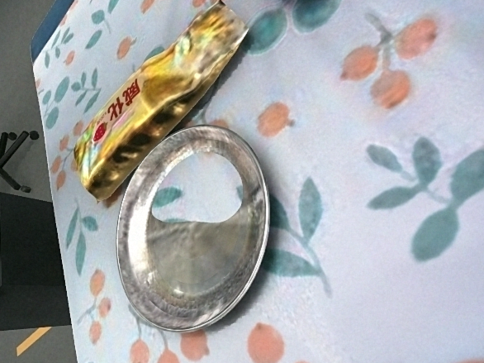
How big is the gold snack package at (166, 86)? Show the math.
Physical size ≈ 17.9 cm
Opposite edges: (80, 179), (235, 13)
Size in pixels = sqrt((235 - 80)^2 + (179 - 13)^2) = 227 px
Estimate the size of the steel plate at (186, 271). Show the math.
Physical size ≈ 13.7 cm
Opposite edges: (172, 332), (213, 124)
Size in pixels = sqrt((213 - 172)^2 + (332 - 124)^2) = 212 px
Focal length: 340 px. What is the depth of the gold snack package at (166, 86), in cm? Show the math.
Depth = focal length * physical size / size in pixels = 340 * 17.9 / 227 = 26.8 cm
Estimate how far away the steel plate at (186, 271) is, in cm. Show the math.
Depth = focal length * physical size / size in pixels = 340 * 13.7 / 212 = 22.0 cm
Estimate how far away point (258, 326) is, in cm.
19.3
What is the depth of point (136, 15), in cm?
35.7
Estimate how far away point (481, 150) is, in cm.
14.9
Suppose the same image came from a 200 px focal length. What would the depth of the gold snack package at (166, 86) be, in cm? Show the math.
Depth = focal length * physical size / size in pixels = 200 * 17.9 / 227 = 15.8 cm
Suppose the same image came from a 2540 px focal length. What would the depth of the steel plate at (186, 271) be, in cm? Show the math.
Depth = focal length * physical size / size in pixels = 2540 * 13.7 / 212 = 164.1 cm
